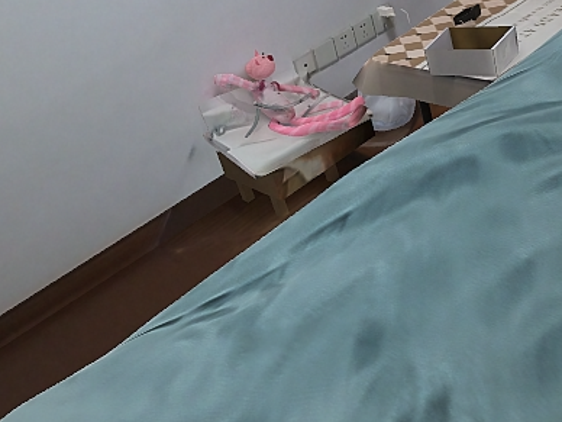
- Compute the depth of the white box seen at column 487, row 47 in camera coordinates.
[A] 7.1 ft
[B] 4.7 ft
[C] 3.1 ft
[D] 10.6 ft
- A
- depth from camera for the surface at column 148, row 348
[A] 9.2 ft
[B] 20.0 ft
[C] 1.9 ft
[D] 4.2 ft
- D
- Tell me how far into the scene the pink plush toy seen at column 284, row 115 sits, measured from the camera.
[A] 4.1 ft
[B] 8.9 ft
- B
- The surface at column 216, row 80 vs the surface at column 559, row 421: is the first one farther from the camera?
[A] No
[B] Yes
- B
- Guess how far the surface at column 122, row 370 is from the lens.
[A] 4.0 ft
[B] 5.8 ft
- A
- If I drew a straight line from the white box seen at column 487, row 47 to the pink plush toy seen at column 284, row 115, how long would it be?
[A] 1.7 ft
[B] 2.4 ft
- B
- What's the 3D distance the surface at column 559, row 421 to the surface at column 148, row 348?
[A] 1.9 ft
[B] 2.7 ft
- A
